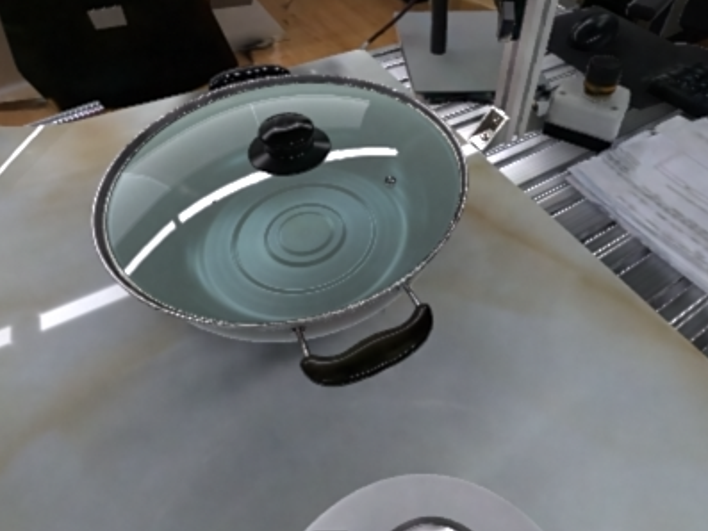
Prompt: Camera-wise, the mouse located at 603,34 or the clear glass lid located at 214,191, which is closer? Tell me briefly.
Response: The clear glass lid is closest.

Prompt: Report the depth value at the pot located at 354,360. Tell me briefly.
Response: That's 25.8 centimetres.

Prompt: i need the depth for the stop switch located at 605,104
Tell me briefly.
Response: Close to 42.8 centimetres.

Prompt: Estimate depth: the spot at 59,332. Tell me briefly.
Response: Around 38.5 centimetres.

